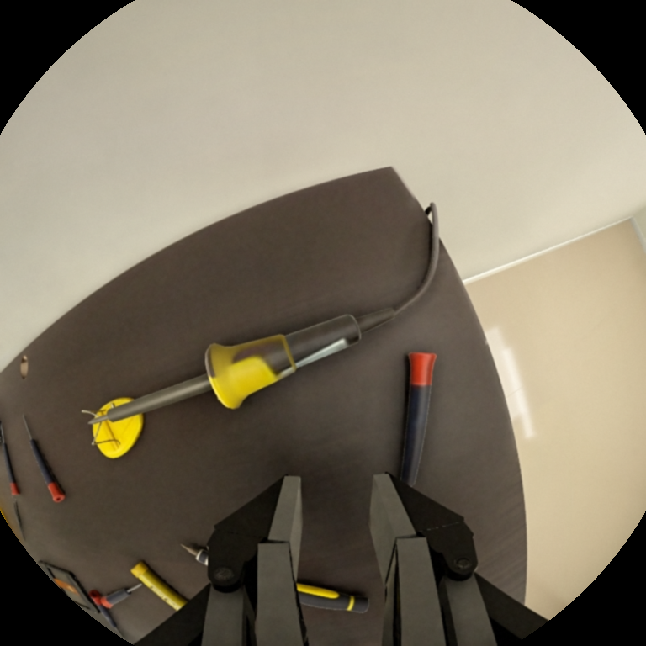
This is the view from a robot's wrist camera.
The z-distance from the camera to the soldering iron @ (239, 380) is 119 mm.
The camera depth at the red capped screwdriver @ (426, 361) is 132 mm.
The grey cord @ (424, 287) lies at roughly 150 mm from the camera.
The distance from the camera to the spot at pixel (456, 294) comes out to 155 mm.
